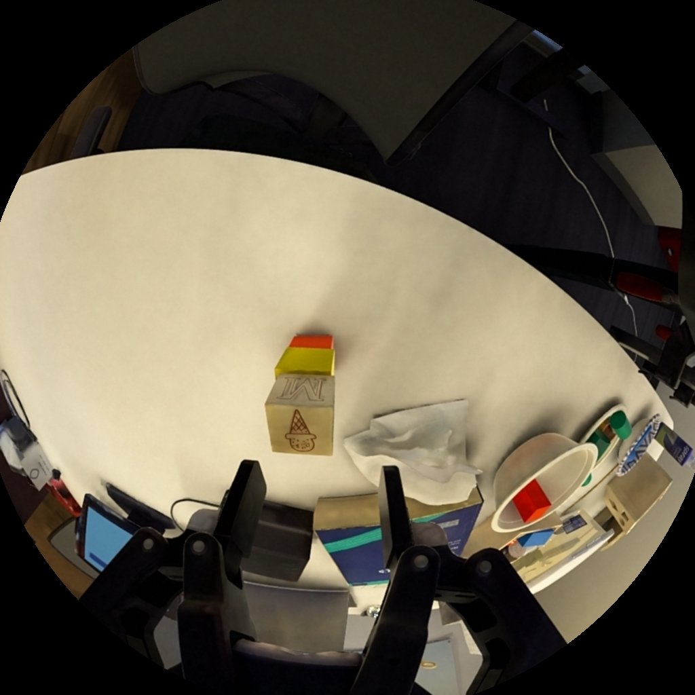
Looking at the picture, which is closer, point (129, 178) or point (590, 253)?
point (129, 178)

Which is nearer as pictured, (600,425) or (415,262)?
(415,262)

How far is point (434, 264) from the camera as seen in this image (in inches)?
6.61

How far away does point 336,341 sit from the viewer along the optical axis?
189mm

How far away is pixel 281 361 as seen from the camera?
0.450 feet

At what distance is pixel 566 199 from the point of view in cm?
72.5

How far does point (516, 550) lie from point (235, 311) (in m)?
0.526

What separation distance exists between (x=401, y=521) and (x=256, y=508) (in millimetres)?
58

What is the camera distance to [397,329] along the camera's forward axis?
0.186 m

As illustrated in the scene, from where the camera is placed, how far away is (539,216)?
2.533ft

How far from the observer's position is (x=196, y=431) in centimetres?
22.6

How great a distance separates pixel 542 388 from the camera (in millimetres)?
207

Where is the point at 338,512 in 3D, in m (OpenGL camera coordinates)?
(-0.010, -0.180, -0.238)

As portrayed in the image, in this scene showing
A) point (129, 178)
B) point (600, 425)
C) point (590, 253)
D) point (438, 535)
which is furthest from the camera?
point (590, 253)

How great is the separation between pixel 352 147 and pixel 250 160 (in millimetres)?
825

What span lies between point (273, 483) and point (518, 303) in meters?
0.305

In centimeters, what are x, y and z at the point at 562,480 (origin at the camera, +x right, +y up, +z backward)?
(29.0, -17.9, -22.1)
